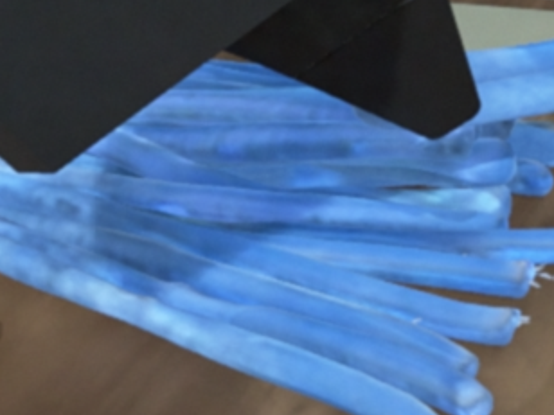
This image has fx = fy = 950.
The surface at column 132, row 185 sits 251 millimeters from the camera.
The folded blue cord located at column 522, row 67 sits 196 millimeters from the camera.
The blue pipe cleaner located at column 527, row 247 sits 228 millimeters from the camera.
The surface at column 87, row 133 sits 84 millimeters from the camera.
